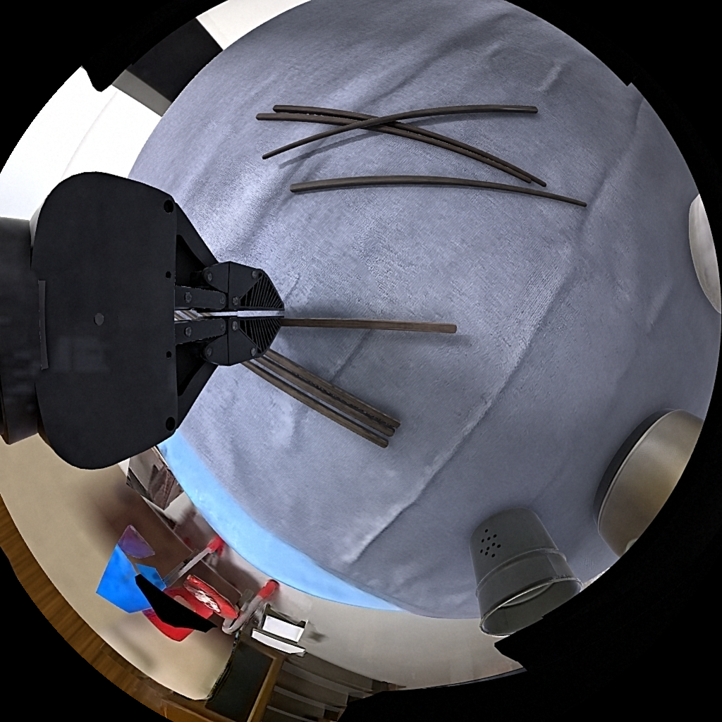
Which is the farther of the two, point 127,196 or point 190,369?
point 190,369

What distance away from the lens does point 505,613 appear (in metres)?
0.153

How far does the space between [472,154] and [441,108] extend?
0.049m

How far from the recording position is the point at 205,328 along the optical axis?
10.7cm

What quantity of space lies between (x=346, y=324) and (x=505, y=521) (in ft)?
0.702

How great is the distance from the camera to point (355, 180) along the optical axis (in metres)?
0.180

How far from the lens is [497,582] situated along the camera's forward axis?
143mm

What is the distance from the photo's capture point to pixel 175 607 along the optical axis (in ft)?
0.027

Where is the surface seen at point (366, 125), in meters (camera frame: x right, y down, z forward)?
(0.004, -0.185, 0.167)

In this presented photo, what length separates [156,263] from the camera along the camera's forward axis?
0.062 metres

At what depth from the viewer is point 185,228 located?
0.298 feet

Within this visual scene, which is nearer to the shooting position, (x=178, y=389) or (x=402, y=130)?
(x=178, y=389)

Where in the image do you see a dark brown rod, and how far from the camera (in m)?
[386,128], 0.169 m

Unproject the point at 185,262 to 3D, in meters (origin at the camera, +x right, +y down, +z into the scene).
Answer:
(-0.076, -0.043, 0.100)

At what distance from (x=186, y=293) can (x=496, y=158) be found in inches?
9.03

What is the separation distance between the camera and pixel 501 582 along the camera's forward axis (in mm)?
140

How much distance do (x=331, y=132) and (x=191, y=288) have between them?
0.570 feet

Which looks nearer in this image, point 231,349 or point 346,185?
point 231,349
